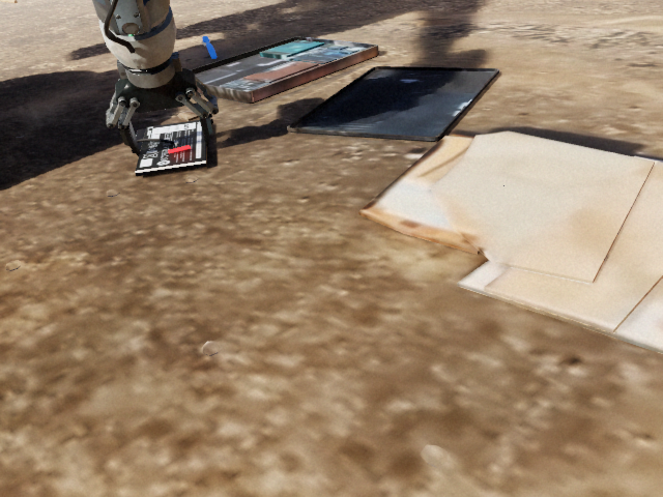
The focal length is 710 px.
Work out how far the beige cardboard panel at column 621, row 274 is from the camera's viewpoint. Roughly is fine. Spell it out.

Fifty-five centimetres

Work out how far the dark laptop cover at column 378, row 108 is from the camera's viewpoint. Roughly is fine. Spell it out.

One hundred centimetres

Work out how far the cardboard sheet at column 413, row 206 is from the camera's viewpoint. Roughly is fine. Spell it out.

Seventy centimetres

Work out how far the spot at pixel column 53, row 60 is from the camera's viewpoint. Roughly is fine. Spell it out.

One hundred fifty-two centimetres

Work out how far the spot at pixel column 480, row 107 is from the camera's viewpoint. Roughly is fine. Spell it out.

Ninety-six centimetres

Work out how far the spot at pixel column 583, row 29 is from the camera's viewpoint. Roughly is fine. Spell it out.

One hundred thirty centimetres

What's the distance from my viewpoint to the spot at pixel column 136, row 340? Roughly is fine. Spell it out.

Fifty-five centimetres

